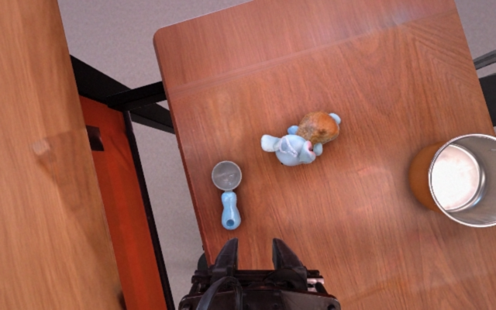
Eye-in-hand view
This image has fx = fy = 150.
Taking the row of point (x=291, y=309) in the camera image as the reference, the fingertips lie above it.
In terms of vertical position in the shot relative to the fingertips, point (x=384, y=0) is further up.
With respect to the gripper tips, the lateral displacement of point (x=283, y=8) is 40 mm to the right.
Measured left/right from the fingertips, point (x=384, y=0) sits 170 mm to the right.
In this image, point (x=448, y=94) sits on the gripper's right.
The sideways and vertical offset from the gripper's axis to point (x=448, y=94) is 245 mm to the right and 177 mm up.
